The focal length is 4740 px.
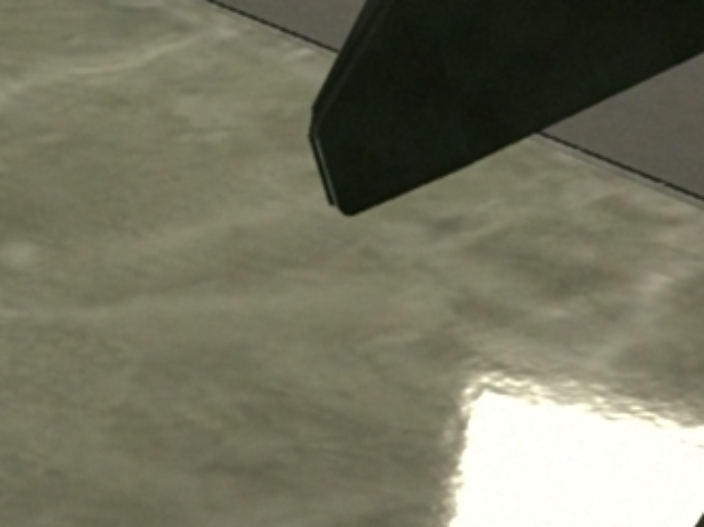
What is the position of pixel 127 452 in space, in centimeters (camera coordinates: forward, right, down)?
(65.5, -3.1, 2.6)

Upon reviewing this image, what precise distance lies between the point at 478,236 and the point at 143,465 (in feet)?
0.25

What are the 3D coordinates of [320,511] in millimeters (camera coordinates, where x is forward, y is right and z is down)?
(644, -4, 34)

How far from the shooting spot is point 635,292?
69.1cm

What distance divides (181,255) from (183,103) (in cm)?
4.4

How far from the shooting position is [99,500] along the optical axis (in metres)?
0.65

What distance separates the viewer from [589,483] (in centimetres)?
65.0

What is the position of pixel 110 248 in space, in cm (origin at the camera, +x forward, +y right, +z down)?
(70.0, -3.6, -0.2)

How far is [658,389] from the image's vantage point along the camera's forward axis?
2.198ft

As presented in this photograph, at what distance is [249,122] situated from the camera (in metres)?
0.73

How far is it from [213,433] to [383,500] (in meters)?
0.03

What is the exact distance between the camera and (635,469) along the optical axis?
653 millimetres

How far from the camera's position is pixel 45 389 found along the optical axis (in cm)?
66.8

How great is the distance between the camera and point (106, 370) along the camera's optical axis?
0.67 metres

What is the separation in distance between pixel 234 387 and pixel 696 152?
3.72 inches

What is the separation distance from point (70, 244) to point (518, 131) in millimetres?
221

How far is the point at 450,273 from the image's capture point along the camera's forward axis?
0.69 meters

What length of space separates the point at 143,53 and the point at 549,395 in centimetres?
11.4
